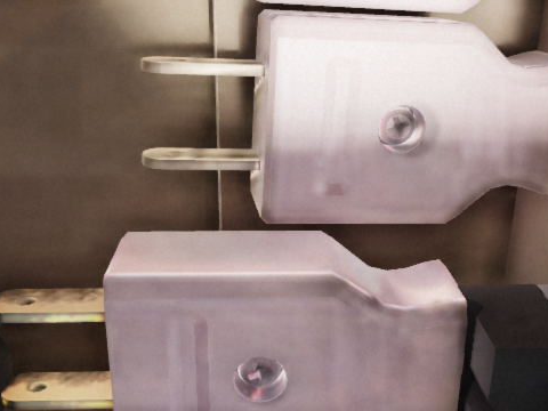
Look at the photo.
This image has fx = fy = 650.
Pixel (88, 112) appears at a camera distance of 9.8 centimeters.
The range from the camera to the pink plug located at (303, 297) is 7.4 centimeters.
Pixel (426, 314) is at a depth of 7.7 centimeters.
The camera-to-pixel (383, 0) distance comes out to 8.0 centimeters.
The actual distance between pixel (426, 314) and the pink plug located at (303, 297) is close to 1.5 centimeters.
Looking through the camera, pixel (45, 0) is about 9.2 centimeters away.
